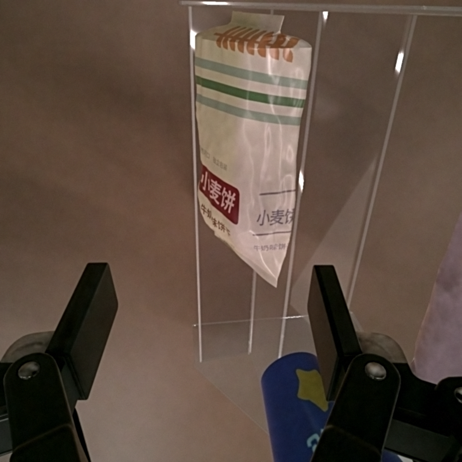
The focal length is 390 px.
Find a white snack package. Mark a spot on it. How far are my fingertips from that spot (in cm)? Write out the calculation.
Where the fingertips would meet: pixel (212, 271), depth ~ 14.4 cm
White snack package: pixel (252, 155), depth ~ 20.4 cm
Ahead = object depth - fingertip depth = 20.4 - 14.4 = 6.0 cm
Right of the fingertips ~ 1.8 cm
Down from the fingertips ~ -5.5 cm
Straight-line distance = sqrt(ahead**2 + right**2 + down**2) = sqrt(6.0**2 + 1.8**2 + (-5.5)**2) = 8.3 cm
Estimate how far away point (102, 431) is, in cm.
50.9
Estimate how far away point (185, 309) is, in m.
0.420
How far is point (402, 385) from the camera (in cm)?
9.6
